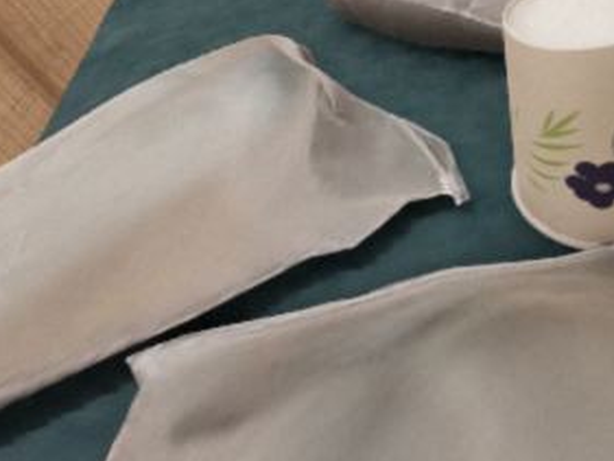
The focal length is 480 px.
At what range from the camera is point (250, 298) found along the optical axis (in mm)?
229

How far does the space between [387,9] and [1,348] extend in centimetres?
26.2

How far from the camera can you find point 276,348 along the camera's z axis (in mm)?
182

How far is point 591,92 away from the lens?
121mm

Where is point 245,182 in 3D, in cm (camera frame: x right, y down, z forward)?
(-2.5, -2.6, 23.0)

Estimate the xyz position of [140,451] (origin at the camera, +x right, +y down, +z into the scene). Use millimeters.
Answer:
(-49, 65, 181)

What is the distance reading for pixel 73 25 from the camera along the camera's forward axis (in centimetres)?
117.8

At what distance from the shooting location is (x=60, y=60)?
3.767ft

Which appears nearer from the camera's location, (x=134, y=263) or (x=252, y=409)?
(x=252, y=409)

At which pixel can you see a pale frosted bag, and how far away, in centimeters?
(223, 164), 23.4 centimeters

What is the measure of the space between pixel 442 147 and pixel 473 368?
12.7 cm

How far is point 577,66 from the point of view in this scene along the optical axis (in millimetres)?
117

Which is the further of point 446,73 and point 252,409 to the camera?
point 446,73

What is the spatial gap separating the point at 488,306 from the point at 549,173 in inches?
2.10

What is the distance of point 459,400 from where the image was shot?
12.0 cm

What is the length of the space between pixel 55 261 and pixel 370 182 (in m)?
0.15

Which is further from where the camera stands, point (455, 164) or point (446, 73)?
point (446, 73)

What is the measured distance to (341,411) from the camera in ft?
0.46

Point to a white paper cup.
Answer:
(573, 134)
